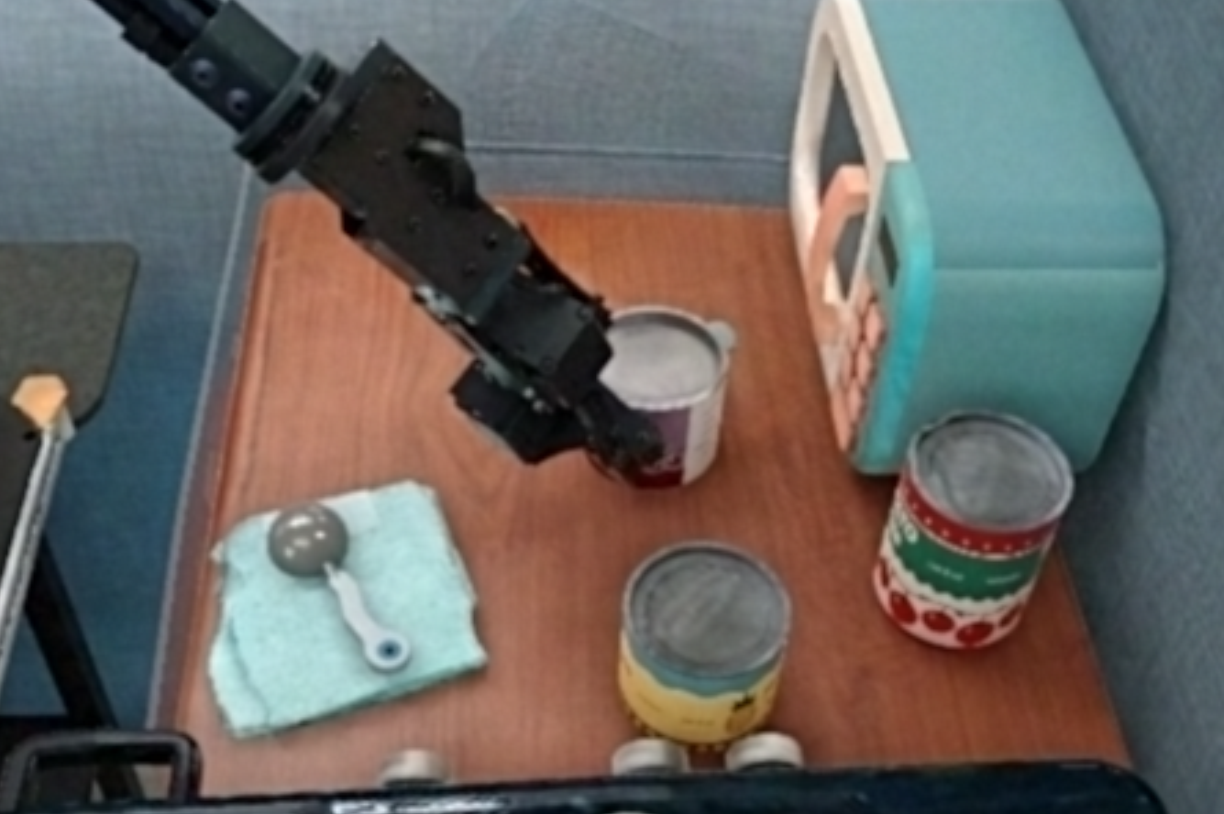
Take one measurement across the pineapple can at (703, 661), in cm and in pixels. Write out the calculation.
Physical size: about 8.4 cm
Edge pixels: (697, 752), (713, 541)
Size in the image = sqrt((713 - 697)^2 + (752 - 541)^2) = 212 px
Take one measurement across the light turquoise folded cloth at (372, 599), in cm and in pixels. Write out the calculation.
Physical size: about 10.8 cm
Edge pixels: (214, 639), (467, 576)
Size in the image = sqrt((467 - 214)^2 + (639 - 576)^2) = 261 px
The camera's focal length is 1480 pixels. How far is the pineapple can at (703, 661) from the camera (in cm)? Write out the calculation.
Depth = focal length * physical size / size in the image = 1480 * 8.4 / 212 = 58.6 cm
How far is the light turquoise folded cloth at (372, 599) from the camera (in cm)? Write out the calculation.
Depth = focal length * physical size / size in the image = 1480 * 10.8 / 261 = 61.2 cm
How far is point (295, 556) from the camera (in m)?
0.623
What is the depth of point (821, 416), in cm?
71.9
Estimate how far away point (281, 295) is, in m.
0.767
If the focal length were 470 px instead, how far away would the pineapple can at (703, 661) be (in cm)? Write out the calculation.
Depth = focal length * physical size / size in the image = 470 * 8.4 / 212 = 18.6 cm
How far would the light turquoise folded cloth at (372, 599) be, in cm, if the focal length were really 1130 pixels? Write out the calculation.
Depth = focal length * physical size / size in the image = 1130 * 10.8 / 261 = 46.8 cm
